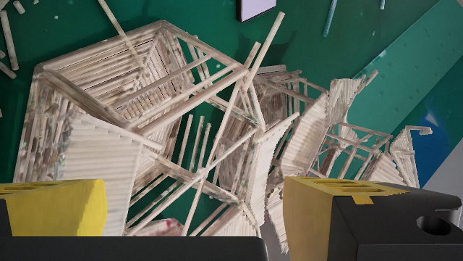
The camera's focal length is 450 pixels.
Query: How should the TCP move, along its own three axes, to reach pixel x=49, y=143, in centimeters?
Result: left by 13.1; down by 5.4; forward by 19.4
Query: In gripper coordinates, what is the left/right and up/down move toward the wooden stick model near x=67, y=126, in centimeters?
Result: left by 8.8; down by 1.6
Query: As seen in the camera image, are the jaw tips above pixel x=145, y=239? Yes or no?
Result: Yes.
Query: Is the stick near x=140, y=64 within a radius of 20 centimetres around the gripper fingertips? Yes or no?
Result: No.
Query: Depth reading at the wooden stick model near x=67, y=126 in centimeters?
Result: 27.6
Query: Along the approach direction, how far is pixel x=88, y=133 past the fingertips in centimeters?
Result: 13.3
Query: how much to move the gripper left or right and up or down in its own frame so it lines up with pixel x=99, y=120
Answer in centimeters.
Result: left by 7.3; down by 1.7
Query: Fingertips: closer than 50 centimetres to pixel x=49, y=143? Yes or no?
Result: Yes.
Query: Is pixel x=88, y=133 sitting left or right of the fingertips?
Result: left
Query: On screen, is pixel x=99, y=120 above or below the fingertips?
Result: Above.
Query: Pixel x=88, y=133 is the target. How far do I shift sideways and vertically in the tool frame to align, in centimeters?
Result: left by 7.9; down by 2.4
